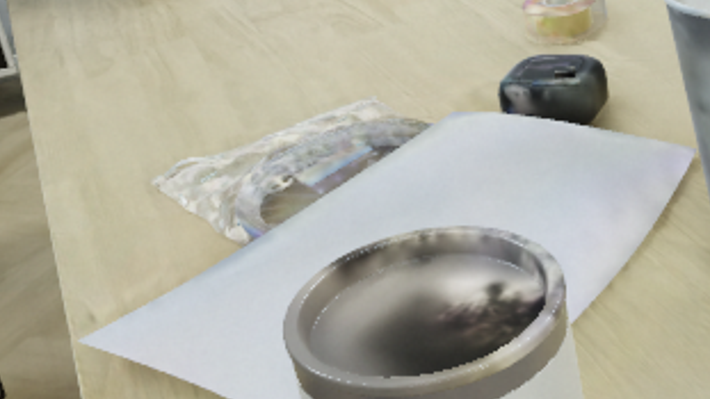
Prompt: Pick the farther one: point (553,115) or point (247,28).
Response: Point (247,28)

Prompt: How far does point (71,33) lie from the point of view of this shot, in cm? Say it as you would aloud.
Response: One hundred seventeen centimetres

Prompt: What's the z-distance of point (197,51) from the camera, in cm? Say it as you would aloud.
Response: One hundred seven centimetres

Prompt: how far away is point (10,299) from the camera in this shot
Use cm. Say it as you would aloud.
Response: Two hundred twenty-two centimetres

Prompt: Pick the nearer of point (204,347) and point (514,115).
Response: Point (204,347)

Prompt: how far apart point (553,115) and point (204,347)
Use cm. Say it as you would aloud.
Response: Twenty-seven centimetres

